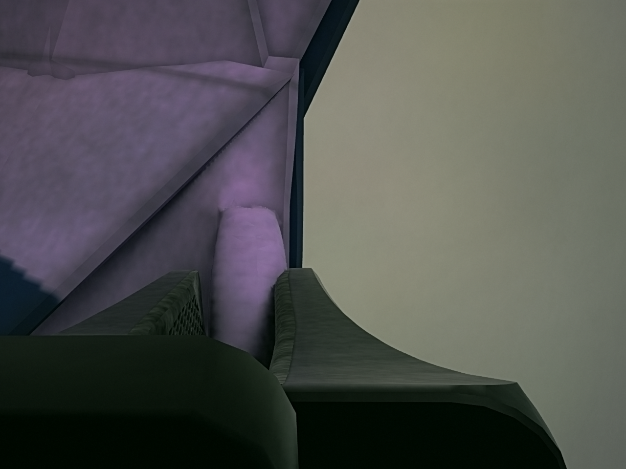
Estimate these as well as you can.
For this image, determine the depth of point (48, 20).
Maybe 15.9 cm.
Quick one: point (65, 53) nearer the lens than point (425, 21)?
Yes.
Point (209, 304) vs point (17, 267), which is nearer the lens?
It's point (209, 304).
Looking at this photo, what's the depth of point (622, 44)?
Estimated at 40.1 cm.
